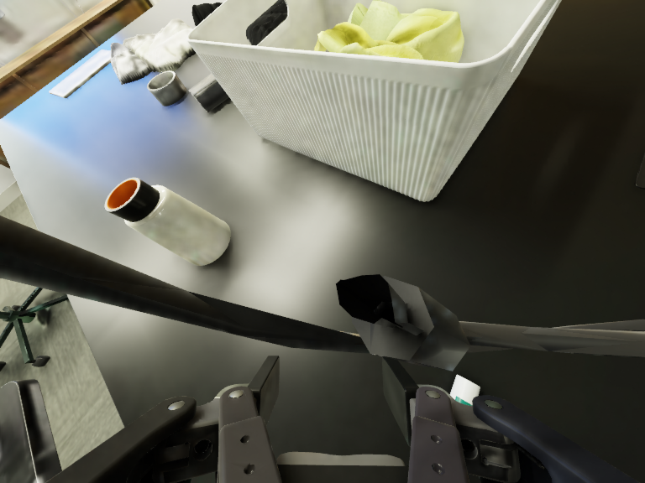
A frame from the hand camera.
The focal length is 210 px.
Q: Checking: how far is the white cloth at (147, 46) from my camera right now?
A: 76 cm
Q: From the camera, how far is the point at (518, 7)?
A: 27 cm
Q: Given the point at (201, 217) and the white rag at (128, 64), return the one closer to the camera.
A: the point at (201, 217)
